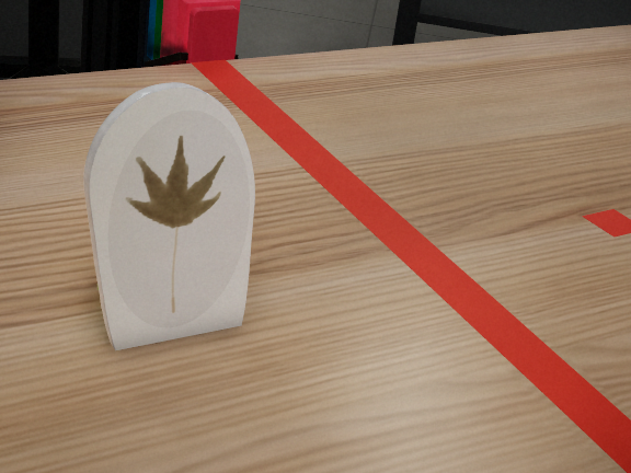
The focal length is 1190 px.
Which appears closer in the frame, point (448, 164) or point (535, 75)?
point (448, 164)

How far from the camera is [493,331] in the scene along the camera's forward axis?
440 millimetres

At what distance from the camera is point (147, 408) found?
377mm

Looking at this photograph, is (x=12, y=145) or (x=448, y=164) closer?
(x=12, y=145)

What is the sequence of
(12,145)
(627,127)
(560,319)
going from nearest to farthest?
(560,319) < (12,145) < (627,127)

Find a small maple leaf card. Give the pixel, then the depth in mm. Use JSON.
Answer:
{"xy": [167, 195], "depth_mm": 382}

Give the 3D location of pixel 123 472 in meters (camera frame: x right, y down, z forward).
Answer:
(-0.056, 0.069, 0.350)

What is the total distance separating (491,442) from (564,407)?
36 millimetres

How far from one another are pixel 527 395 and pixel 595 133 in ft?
0.797

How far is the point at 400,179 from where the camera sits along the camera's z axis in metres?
0.539

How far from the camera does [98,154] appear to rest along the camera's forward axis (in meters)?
0.365

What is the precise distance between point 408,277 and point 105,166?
146 millimetres

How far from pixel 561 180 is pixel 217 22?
198 millimetres

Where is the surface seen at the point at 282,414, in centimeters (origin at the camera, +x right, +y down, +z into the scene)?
(-1.1, 5.7, 38.3)

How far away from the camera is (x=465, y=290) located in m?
0.463

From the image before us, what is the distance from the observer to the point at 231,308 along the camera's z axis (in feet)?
1.366

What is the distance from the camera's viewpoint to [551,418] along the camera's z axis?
39.9 centimetres

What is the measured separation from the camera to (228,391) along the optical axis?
390 millimetres
